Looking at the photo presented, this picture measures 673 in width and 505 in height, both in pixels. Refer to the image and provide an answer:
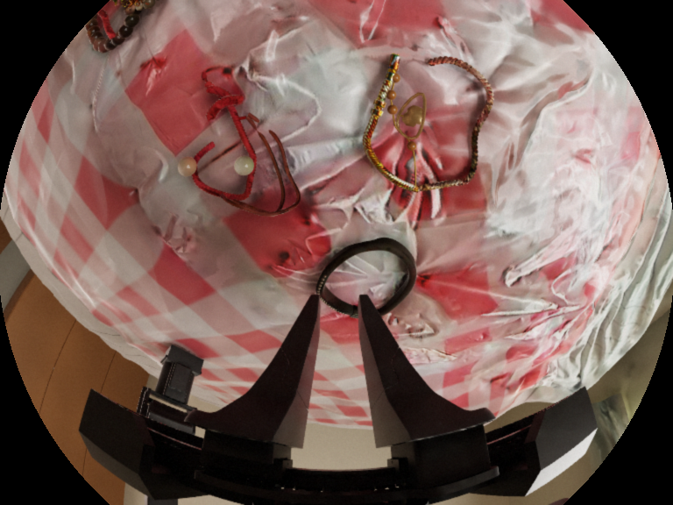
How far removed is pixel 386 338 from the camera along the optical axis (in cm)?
8.6

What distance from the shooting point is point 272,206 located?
133 millimetres

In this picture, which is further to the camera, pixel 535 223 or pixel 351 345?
pixel 351 345

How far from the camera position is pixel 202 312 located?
0.21 meters

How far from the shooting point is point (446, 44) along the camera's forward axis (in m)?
0.07

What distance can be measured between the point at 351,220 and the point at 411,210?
37 mm

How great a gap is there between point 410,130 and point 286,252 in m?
0.11

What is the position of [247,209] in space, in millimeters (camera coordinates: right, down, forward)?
(-44, -21, 108)

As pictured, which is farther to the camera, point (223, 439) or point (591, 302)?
point (591, 302)

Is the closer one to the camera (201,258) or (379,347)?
(379,347)

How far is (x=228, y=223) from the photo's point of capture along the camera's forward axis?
140mm

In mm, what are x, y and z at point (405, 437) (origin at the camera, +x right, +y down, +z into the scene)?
(18, 49, 46)

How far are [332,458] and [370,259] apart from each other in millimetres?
1557

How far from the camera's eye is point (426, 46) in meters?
0.07

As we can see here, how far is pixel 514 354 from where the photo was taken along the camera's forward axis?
0.28m

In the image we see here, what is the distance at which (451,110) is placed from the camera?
0.308ft

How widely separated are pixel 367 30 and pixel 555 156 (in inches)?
5.57
